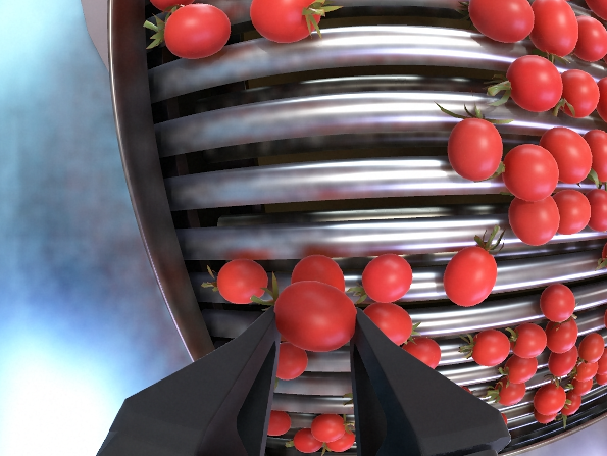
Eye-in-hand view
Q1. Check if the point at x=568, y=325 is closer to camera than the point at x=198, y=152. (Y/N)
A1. Y

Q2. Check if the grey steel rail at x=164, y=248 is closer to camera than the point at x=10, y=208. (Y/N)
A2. N

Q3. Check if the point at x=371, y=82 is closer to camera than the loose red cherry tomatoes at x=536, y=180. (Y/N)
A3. N

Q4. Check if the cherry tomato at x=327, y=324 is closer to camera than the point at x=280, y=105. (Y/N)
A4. Y

